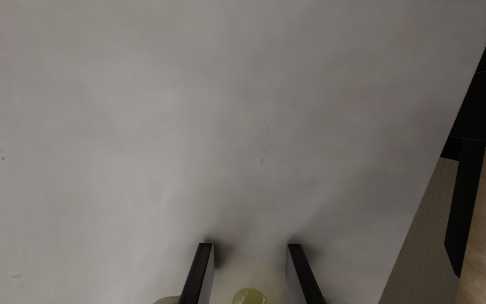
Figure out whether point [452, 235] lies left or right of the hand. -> right
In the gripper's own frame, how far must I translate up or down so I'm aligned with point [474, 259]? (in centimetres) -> 9 cm down
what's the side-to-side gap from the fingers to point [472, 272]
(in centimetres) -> 27 cm right
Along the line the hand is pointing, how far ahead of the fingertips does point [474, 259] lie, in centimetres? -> 9 cm
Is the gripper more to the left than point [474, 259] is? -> yes
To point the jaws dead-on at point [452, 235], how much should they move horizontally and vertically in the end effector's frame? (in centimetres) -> 30 cm right, 10 cm down
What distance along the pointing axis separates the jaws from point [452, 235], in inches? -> 5 in
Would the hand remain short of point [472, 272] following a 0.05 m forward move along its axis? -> yes
